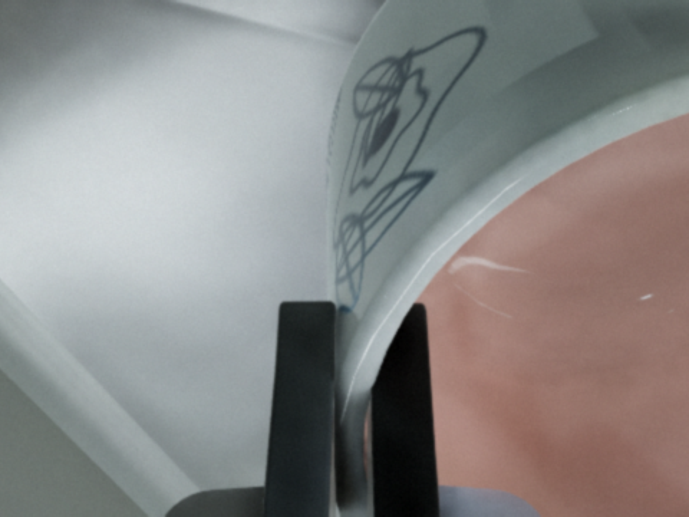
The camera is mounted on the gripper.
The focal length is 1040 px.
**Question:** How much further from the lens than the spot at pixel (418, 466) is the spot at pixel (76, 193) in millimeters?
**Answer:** around 118 mm

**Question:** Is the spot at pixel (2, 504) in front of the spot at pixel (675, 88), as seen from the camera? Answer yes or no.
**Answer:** no

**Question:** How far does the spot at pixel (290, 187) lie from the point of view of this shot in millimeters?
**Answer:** around 233 mm

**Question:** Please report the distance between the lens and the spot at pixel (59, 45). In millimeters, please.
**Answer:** around 212 mm

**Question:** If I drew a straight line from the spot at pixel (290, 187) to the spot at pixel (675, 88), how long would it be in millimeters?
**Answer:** around 139 mm

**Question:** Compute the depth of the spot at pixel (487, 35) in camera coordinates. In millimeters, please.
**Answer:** around 131 mm

